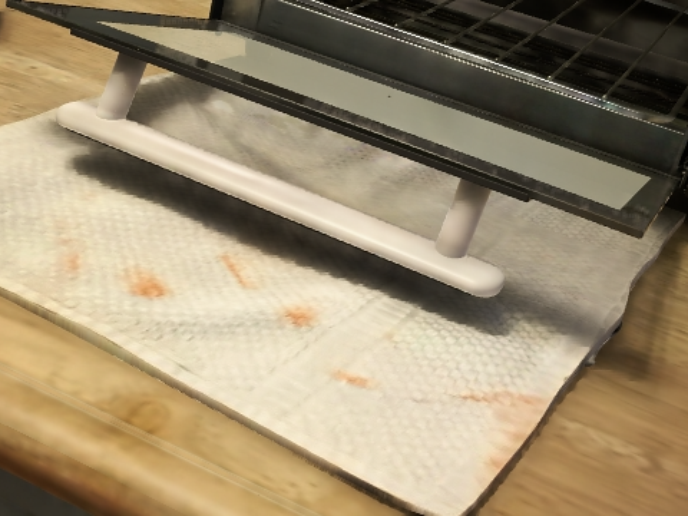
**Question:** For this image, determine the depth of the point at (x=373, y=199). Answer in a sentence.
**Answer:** The distance between the lens and the point at (x=373, y=199) is 42.9 cm.

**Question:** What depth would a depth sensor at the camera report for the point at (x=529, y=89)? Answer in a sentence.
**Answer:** Measured from the camera, the point at (x=529, y=89) is 49.7 cm away.

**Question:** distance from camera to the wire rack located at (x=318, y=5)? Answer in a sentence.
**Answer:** Measured from the camera, the wire rack located at (x=318, y=5) is 42.1 cm away.

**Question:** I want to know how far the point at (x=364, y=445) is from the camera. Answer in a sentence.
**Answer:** Along the camera's viewing axis, the point at (x=364, y=445) is 27.8 cm out.

